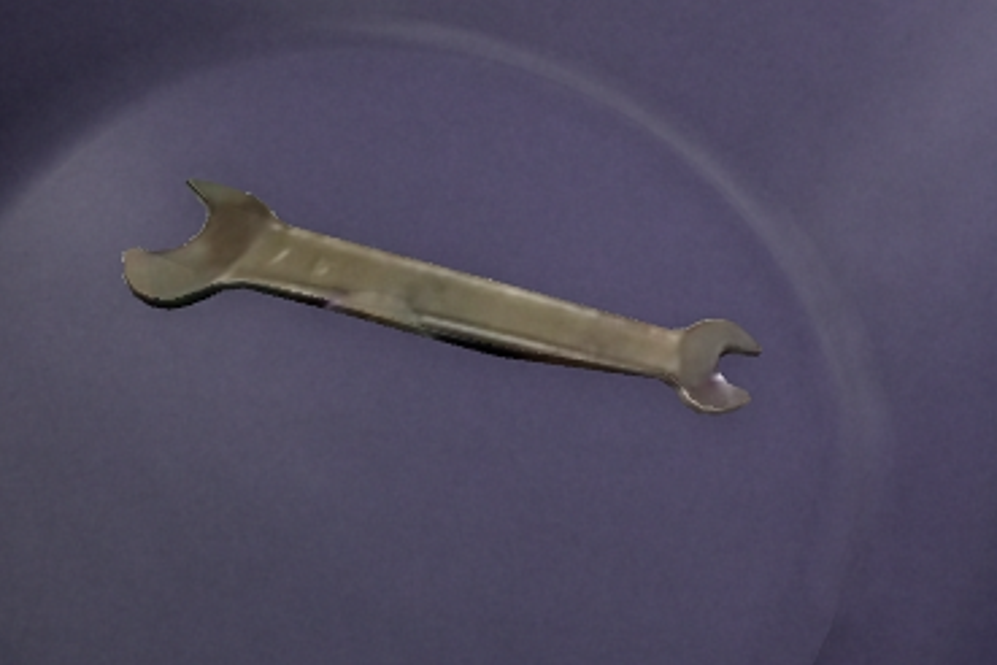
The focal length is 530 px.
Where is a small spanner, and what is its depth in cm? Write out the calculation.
Pixel: (352, 282)
Endpoints: (184, 245), (759, 356)
Size in pixels = √((759 - 184)² + (356 - 245)²) = 586 px
Actual size ≈ 11.5 cm
Depth = focal length · actual size / size in pixels = 530 · 11.5 / 586 = 10.4 cm
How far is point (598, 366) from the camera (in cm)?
10.0
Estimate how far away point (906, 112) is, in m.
0.107
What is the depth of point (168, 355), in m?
0.089
